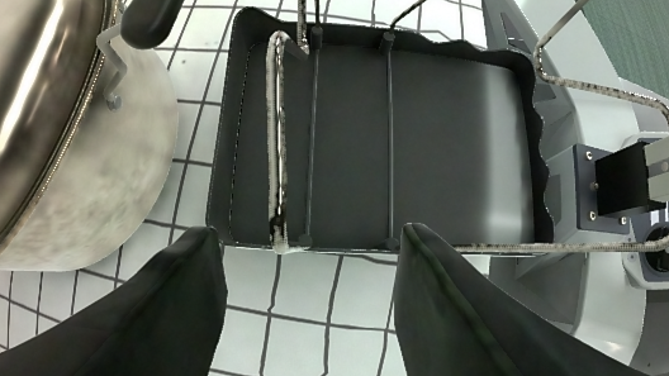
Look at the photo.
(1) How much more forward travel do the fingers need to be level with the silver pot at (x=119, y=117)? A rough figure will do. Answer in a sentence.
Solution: The remaining forward travel before the fingers are even with the silver pot at (x=119, y=117) is 4 inches.
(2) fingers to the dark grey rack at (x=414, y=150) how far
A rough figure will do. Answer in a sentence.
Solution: The straight-line distance between the gripper tips and the dark grey rack is 6 inches.
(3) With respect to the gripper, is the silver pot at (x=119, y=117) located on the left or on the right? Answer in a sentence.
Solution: Relative to the gripper, the silver pot at (x=119, y=117) is on the left.
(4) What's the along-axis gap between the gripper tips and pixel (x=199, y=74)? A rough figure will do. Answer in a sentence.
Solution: Looking down the gripper's axis, the fingertips are behind pixel (x=199, y=74) by 8 inches.
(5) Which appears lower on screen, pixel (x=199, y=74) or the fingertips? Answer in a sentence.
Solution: The fingertips are lower in the 2D image.
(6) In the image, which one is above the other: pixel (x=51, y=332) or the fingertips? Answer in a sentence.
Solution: In the image, the fingertips are above pixel (x=51, y=332).
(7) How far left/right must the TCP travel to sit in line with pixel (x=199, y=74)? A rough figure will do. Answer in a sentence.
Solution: The left/right gap between the gripper fingers and pixel (x=199, y=74) measures 4 inches to the left.
